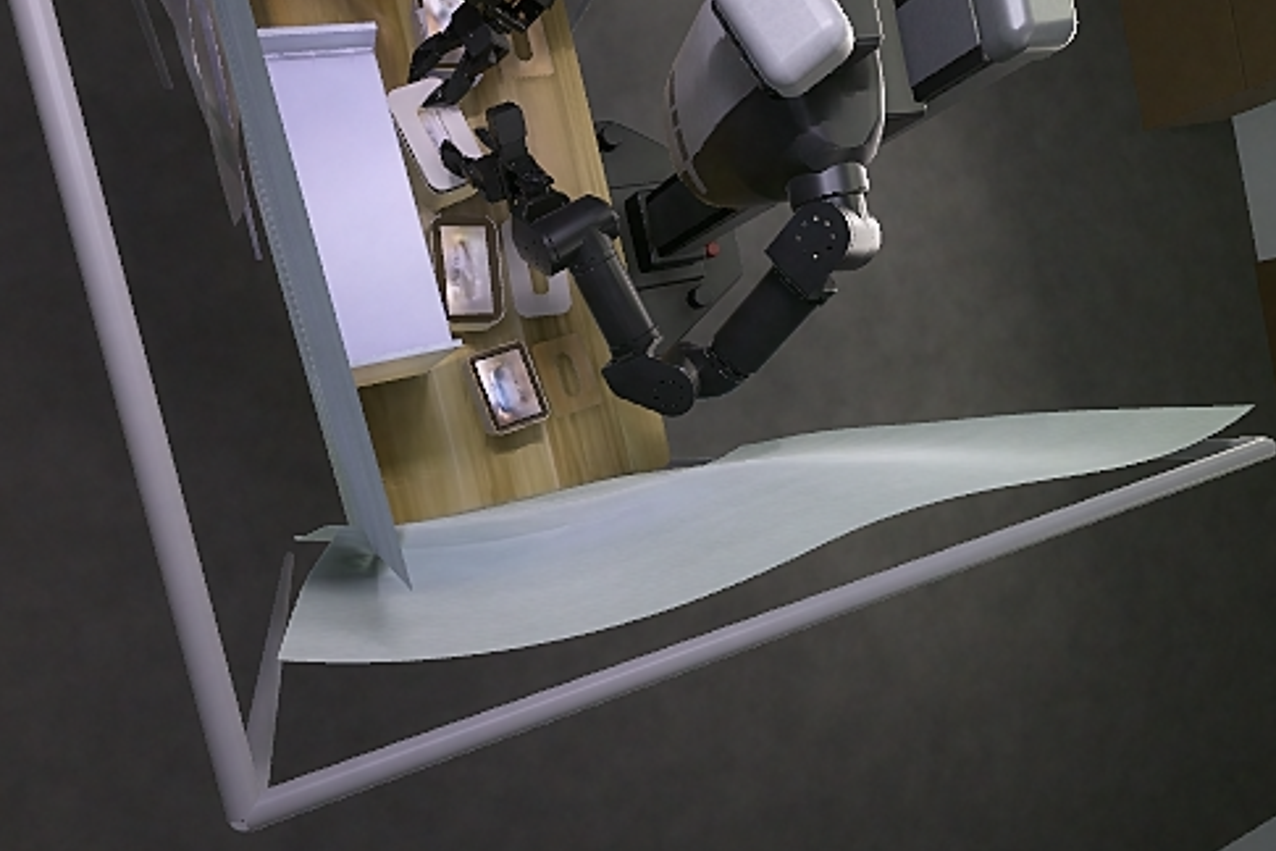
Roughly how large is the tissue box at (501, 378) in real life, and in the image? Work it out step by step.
Real span ~ 14.5 cm
Edges: (490, 349), (520, 428)
Span in pixels = sqrt((520 - 490)**2 + (428 - 349)**2) = 85 px
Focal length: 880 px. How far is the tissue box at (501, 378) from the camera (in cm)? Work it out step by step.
Distance = focal length * real span / span in pixels = 880 * 14.5 / 85 = 150.1 cm
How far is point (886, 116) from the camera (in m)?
1.167
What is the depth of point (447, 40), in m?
1.367
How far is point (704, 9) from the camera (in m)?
1.168
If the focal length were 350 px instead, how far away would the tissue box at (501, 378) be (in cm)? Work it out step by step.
Distance = focal length * real span / span in pixels = 350 * 14.5 / 85 = 59.7 cm
